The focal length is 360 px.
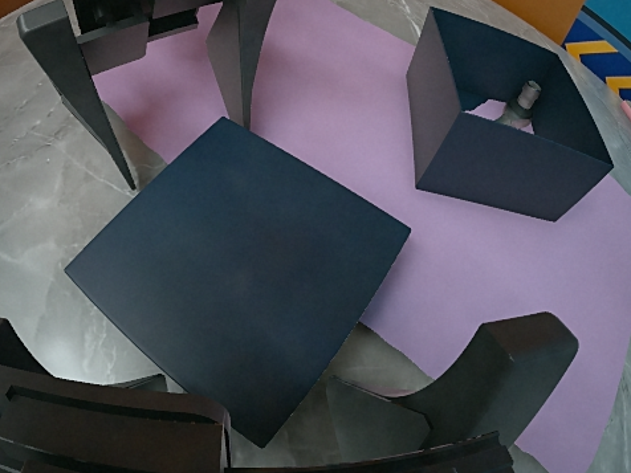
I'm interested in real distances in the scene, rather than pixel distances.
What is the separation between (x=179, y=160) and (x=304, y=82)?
134mm

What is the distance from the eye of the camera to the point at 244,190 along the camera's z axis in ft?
0.600

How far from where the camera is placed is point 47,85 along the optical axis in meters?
0.237

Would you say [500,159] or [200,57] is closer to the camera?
[500,159]

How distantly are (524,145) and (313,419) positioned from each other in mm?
185

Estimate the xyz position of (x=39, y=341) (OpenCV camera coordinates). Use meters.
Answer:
(-0.149, 0.063, 0.153)

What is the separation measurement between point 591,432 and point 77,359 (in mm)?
322

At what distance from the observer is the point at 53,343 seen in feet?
0.508

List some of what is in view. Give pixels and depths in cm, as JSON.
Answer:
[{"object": "dark blue box lid", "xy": [255, 251], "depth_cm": 16.9}]

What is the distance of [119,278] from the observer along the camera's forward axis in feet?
0.500

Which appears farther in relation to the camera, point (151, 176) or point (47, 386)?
point (151, 176)

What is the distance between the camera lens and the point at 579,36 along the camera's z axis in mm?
396

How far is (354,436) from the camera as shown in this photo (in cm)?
11.8

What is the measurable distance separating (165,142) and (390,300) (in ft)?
0.573

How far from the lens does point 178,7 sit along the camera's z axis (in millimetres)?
148

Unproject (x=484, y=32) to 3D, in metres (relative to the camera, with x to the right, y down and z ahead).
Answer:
(0.144, -0.157, 0.240)

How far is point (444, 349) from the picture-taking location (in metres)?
0.190

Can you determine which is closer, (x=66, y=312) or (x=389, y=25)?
(x=66, y=312)
